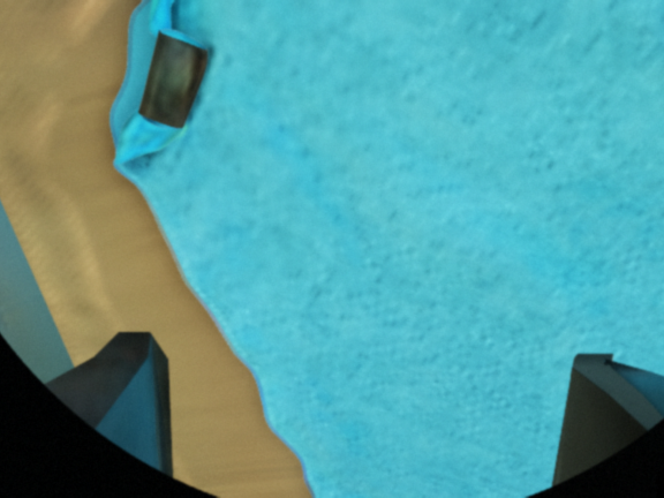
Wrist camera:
> Can you tell me whether the point at (453, 170) or the point at (229, 427) is closer to the camera?
It looks like the point at (453, 170) is nearer.
> Going by depth from the camera, is the point at (579, 137) the nearer one relative to the point at (182, 276)? (Y/N)
Y.
> Say which is more distant from the camera: the point at (341, 380) or the point at (631, 197).
The point at (341, 380), by depth.
> Checking: how far is the point at (166, 287) from my camera right now (centimetres)?
23.8 centimetres.
> I'm wondering how far the point at (341, 380) is from the point at (631, 197). Give it in centimetres.
Straight line: 12.9 centimetres.
